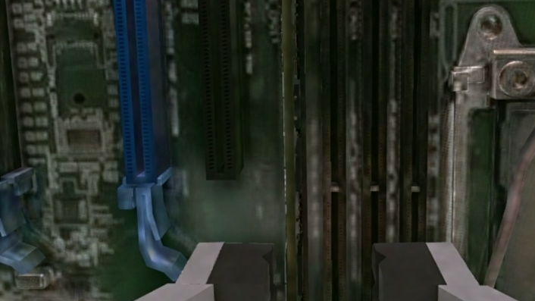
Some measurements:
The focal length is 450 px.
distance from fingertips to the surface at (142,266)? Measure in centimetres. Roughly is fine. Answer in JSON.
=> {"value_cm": 6}
